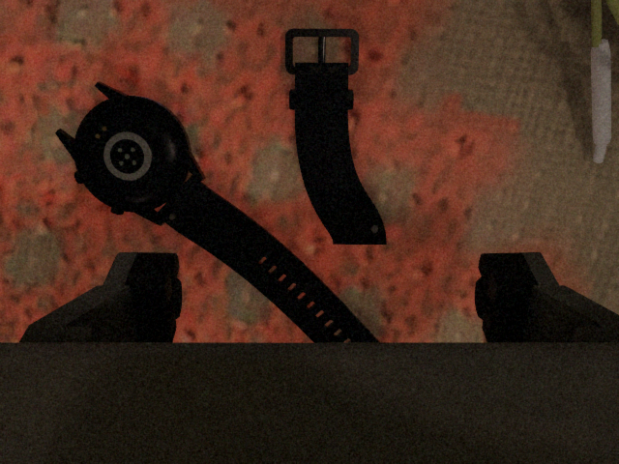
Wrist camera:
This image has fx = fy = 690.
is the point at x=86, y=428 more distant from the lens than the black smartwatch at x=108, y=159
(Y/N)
N
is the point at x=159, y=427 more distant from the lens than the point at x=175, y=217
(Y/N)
N
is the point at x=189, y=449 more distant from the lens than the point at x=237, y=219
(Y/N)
N
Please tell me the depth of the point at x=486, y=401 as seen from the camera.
4.5 inches, roughly.
